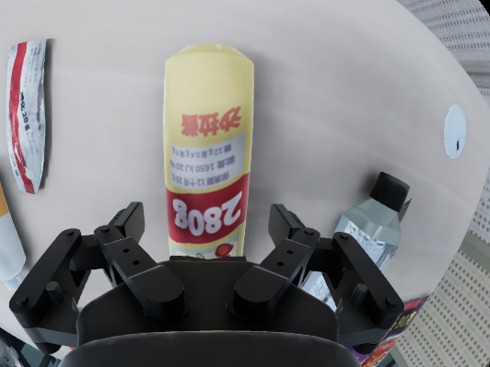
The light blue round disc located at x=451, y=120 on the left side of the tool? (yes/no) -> no
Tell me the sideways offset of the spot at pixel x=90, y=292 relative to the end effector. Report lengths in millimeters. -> I'd say 143 millimeters to the left.
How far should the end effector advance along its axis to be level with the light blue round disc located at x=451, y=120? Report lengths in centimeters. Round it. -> 3 centimeters from the fingertips.
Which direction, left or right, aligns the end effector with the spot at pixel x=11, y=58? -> It's left for the spot at pixel x=11, y=58.
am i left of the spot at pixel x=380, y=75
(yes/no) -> yes
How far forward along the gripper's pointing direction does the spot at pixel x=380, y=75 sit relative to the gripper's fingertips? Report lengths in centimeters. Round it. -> Still 4 centimeters.
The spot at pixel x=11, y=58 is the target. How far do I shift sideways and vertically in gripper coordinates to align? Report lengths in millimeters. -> Move 189 millimeters to the left and 143 millimeters up.
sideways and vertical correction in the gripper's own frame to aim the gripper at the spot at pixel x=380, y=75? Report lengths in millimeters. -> To line the gripper up with the spot at pixel x=380, y=75 in its own frame, it should move 165 millimeters to the right and 118 millimeters up.
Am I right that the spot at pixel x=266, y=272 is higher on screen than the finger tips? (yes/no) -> No.
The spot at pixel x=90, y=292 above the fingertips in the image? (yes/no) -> No.
